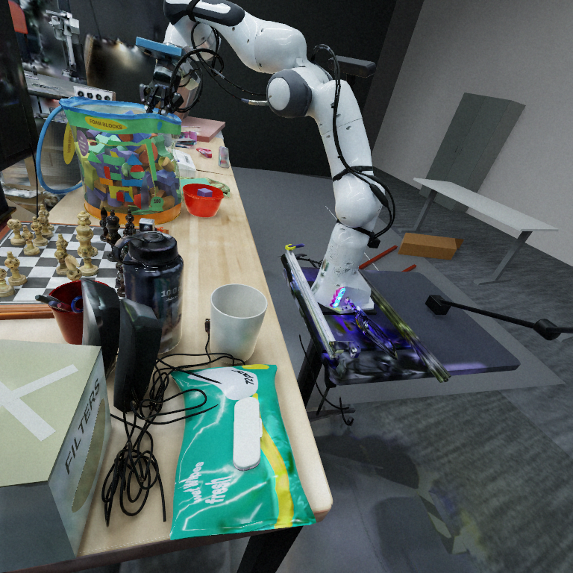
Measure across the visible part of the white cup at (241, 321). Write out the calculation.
Physical span: about 9.0 cm
Opposite edges: (210, 313), (260, 327)
Span in the image = sqrt((260 - 210)^2 + (327 - 313)^2) = 52 px
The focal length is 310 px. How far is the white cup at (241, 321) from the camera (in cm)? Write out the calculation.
Distance from the camera = focal length * physical span / span in the image = 310 * 9.0 / 52 = 53.7 cm
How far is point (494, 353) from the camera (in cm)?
99.4
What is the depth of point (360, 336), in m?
0.912
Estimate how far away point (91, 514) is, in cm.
34.9
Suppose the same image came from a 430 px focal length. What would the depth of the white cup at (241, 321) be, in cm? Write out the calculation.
Distance from the camera = focal length * physical span / span in the image = 430 * 9.0 / 52 = 74.4 cm
